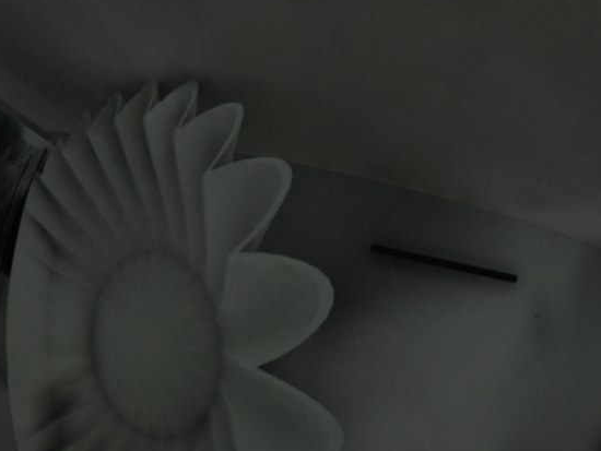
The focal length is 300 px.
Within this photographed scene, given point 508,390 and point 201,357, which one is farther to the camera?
point 201,357

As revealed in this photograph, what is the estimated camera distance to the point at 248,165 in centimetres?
7.1

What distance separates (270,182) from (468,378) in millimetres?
98

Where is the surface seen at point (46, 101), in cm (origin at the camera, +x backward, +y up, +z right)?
(-17.2, 10.6, -21.9)

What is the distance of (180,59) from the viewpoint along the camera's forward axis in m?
0.086

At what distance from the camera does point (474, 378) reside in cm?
8.7

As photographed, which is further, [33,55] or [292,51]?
[33,55]

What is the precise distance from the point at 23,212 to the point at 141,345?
0.343 ft

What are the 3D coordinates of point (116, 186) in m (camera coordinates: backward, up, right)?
(-0.129, 0.020, -0.093)

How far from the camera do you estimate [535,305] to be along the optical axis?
87 millimetres

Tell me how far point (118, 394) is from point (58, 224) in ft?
0.341

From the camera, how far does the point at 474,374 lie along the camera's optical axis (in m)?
0.087

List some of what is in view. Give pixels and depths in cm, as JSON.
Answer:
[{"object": "white coffee filters", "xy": [105, 365], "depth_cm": 13.3}, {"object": "thin black strip", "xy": [422, 259], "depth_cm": 10.5}]

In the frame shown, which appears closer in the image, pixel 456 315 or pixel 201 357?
pixel 456 315

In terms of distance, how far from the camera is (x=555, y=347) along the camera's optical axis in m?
0.078

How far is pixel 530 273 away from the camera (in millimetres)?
92

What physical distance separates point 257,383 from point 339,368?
0.040 m

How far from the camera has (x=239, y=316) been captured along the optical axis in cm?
9.3
